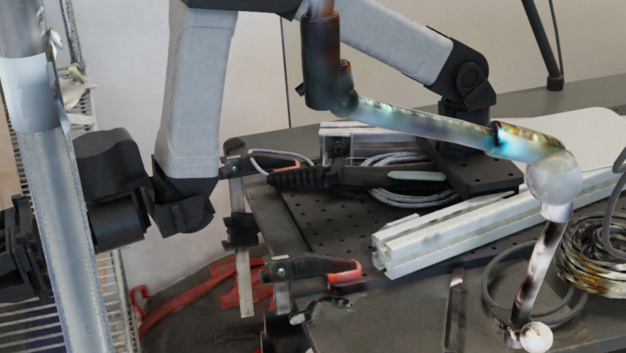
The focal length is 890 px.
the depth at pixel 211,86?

Somewhere near 89.4 centimetres.

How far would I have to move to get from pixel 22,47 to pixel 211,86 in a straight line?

Around 49.1 centimetres.

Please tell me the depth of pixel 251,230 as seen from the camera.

120.9 centimetres from the camera.

